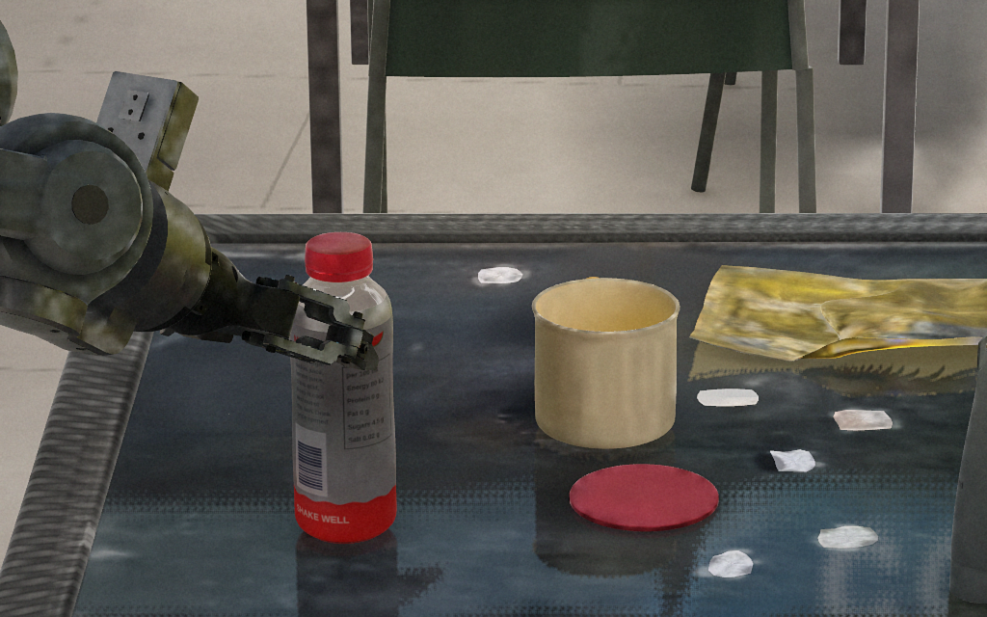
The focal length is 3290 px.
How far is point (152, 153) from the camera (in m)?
1.655
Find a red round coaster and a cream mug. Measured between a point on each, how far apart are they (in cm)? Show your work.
Red round coaster: pixel (685, 502), depth ≈ 197.5 cm
Cream mug: pixel (586, 342), depth ≈ 202.2 cm
Gap in the image plane ≈ 11.2 cm
Depth gap = 202.2 − 197.5 = 4.7 cm
Total distance = √(gap in the image plane² + depth gap²) = √(11.2² + 4.7²) = 12.1 cm
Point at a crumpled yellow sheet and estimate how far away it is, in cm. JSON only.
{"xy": [877, 308], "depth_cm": 222.8}
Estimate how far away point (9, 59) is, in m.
2.033
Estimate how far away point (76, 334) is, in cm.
159.5
